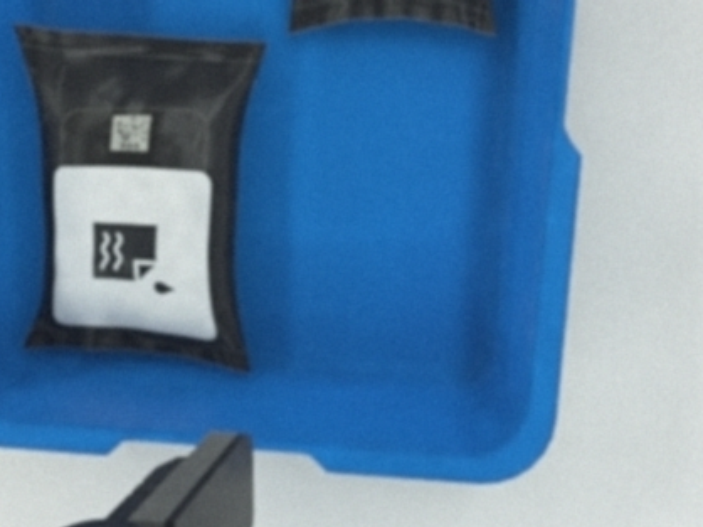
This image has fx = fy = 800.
**Question:** lateral offset of the black package located at 115,270 from the end effector's fingertips. Report lengths in mm.
**Answer:** 145 left

**Question:** What's the forward offset of the black package located at 115,270 from the fingertips along the tool axis, in mm? Digits only.
**Answer:** 163

**Question:** Compute the x-y correction (tool frame, no approach) needed to point the gripper at the spot at 105,223. Report lengths in mm.
**Answer:** 147 left and 31 up

**Question:** Before approaching the spot at 515,145, how far must I move horizontally and vertically to be lined up, in mm?
**Answer:** 11 right and 59 up

**Question:** Left or right: which way must the jaws travel to line up with the spot at 337,214?
**Answer:** left

